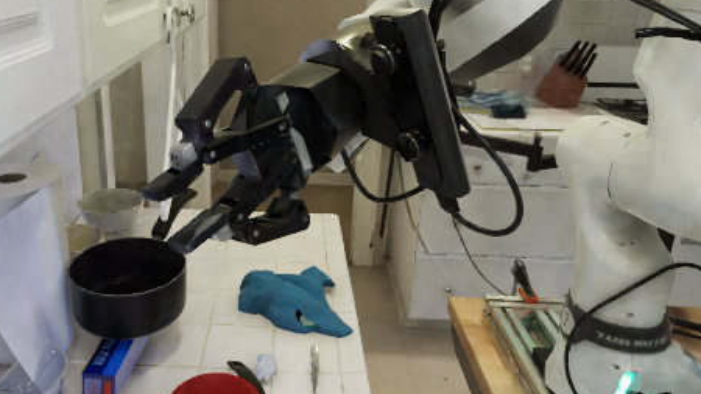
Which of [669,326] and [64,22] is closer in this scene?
[64,22]

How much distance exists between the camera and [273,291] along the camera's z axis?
101.8cm

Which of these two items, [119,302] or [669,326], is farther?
[669,326]

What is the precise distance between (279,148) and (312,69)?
0.066 meters

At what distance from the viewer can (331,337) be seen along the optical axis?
0.999 metres

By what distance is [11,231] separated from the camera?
0.713 meters

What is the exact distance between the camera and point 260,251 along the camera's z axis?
1.243 meters

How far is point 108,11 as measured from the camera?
553mm

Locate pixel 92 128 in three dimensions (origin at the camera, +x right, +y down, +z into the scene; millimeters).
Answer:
(-661, -174, 1393)

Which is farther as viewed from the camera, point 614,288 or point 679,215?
point 614,288

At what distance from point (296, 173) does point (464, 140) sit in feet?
2.956

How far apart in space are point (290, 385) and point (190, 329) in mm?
210

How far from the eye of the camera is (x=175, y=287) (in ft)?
2.843

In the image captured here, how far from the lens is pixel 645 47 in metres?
0.757

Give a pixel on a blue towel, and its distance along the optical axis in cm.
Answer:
(299, 307), 100.7 cm

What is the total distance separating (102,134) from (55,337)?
749 millimetres

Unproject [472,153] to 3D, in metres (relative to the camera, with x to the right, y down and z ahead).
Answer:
(0.438, -0.168, 2.252)

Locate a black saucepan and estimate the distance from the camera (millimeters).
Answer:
(131,306), 818 millimeters

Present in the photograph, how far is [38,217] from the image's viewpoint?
2.532 ft
